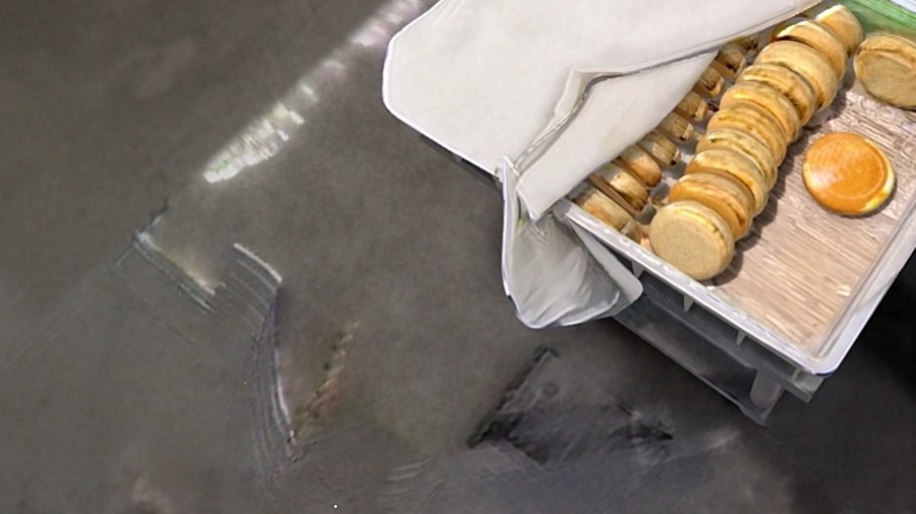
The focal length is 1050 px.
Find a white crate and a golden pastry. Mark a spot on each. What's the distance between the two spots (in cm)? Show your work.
White crate: at (641, 259), depth ≈ 115.0 cm
Golden pastry: at (790, 120), depth ≈ 119.9 cm
Gap in the image plane ≈ 23.6 cm
Depth gap = 119.9 - 115.0 = 4.9 cm
Total distance = √(gap in the image plane² + depth gap²) = √(23.6² + 4.9²) = 24.1 cm
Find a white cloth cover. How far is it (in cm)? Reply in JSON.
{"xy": [567, 79], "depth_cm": 123.2}
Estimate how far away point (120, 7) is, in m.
2.56
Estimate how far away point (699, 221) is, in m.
1.17
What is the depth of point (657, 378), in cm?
196.5
